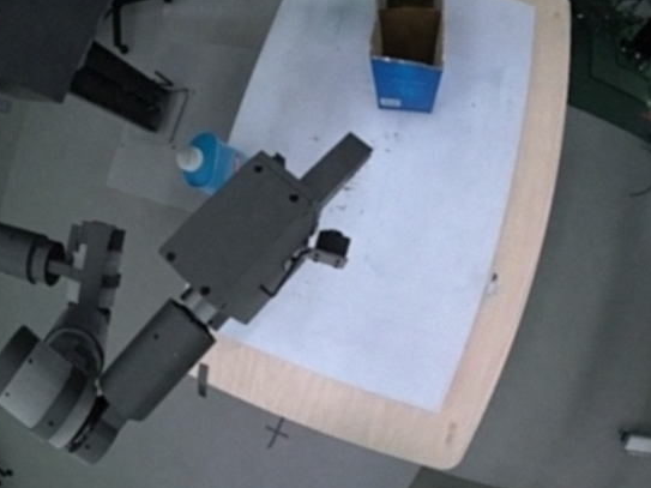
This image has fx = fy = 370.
From the camera, the spot at pixel column 566, row 206 is more distant than the spot at pixel column 35, row 404 by 95 cm.
Between the spot at pixel column 600, row 97 and the spot at pixel column 448, row 252, the one more in the foreground is the spot at pixel column 448, row 252.
In the comparison between the spot at pixel column 156, row 89 and the spot at pixel column 349, row 121, the closer to the camera is the spot at pixel column 349, row 121.
The spot at pixel column 299, row 476 appears at a camera distance of 126 cm.
Measured point to point, the spot at pixel column 600, row 97 and the spot at pixel column 349, row 121 are 120 cm apart.
